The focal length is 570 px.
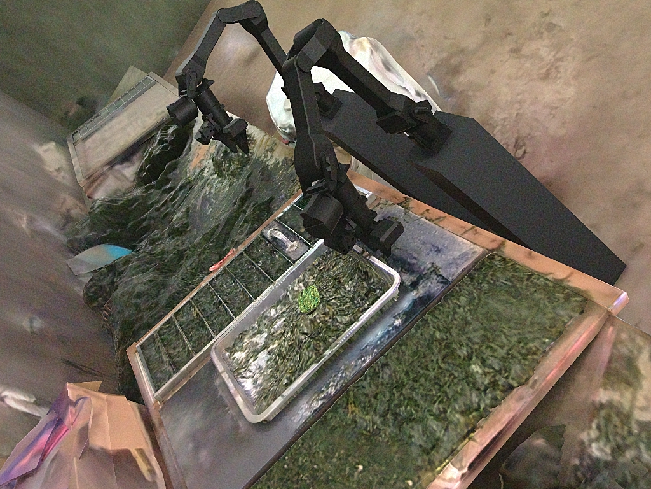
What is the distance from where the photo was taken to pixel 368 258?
116.8cm

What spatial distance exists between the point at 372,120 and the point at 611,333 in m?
1.082

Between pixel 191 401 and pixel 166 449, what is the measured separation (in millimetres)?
107

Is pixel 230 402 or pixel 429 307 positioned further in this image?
pixel 230 402

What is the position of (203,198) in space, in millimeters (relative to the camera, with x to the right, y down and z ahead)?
(-491, -183, 2317)

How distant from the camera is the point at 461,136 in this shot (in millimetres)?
1274

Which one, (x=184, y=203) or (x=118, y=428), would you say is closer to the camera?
(x=118, y=428)

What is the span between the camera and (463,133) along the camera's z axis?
1.274 m

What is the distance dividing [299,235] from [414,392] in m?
0.612

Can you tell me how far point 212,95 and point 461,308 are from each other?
0.923 metres

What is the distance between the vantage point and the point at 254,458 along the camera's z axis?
1.021m

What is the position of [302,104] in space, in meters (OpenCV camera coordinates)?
(-0.042, -0.255, 1.048)

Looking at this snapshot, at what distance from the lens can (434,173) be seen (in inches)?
52.13

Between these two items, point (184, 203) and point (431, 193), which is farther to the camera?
point (184, 203)

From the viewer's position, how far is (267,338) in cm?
121.7

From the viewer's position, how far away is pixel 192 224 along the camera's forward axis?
2279 millimetres

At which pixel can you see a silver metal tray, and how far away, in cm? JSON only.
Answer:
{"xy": [215, 357], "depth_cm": 122.3}

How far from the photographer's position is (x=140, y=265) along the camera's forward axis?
2212 millimetres
